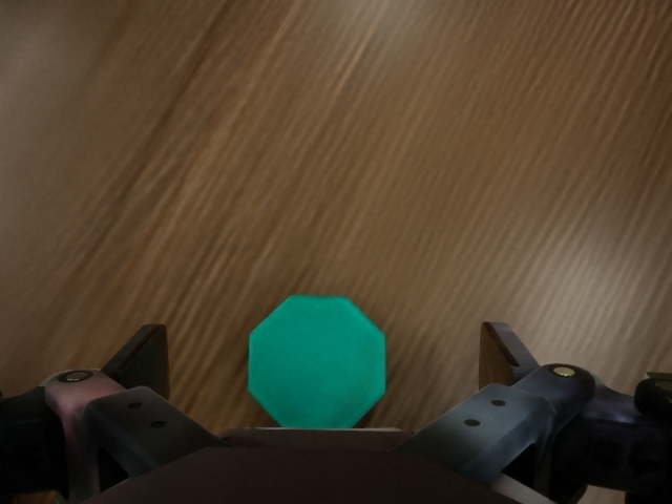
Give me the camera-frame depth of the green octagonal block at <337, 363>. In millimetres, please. 169 millimeters, roughly.
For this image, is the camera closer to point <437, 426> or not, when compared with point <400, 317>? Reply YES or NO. YES
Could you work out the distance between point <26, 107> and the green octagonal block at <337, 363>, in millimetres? Roughly 156 millimeters.
